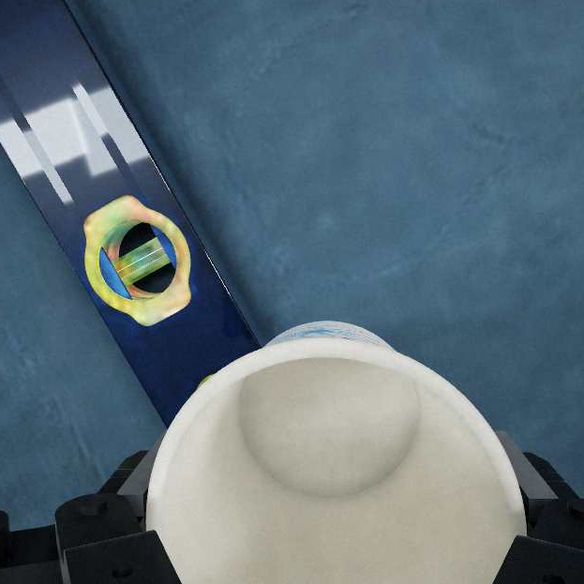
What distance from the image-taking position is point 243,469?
0.178 m

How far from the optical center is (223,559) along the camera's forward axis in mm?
142

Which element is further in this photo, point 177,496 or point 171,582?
point 177,496

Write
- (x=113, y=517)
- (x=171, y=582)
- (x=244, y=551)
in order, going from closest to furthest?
(x=171, y=582) < (x=113, y=517) < (x=244, y=551)

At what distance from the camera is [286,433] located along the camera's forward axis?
7.42 inches

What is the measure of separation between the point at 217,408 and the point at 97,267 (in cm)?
11.1

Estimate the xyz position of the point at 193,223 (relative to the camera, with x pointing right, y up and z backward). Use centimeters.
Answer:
(-3.7, 2.6, -23.9)

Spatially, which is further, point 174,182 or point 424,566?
point 174,182

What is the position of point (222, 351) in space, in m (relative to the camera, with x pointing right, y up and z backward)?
(-0.026, -0.022, -0.240)

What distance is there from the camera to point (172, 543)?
120 millimetres

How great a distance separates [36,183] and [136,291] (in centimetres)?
5.5

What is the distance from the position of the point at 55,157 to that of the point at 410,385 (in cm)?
15.1

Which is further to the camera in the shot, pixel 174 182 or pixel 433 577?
pixel 174 182

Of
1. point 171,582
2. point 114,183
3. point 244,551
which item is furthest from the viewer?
point 114,183

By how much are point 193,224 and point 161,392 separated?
6.4 centimetres

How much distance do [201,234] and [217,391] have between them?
0.139 m

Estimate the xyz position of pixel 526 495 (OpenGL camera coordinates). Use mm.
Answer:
(40, -35, -111)

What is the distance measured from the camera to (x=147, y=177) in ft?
0.765

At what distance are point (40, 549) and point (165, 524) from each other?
0.072 ft

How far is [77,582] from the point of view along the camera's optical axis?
7.7cm

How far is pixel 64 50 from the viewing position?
0.229m

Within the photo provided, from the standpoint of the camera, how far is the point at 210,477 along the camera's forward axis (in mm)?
151

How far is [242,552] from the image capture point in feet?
0.493
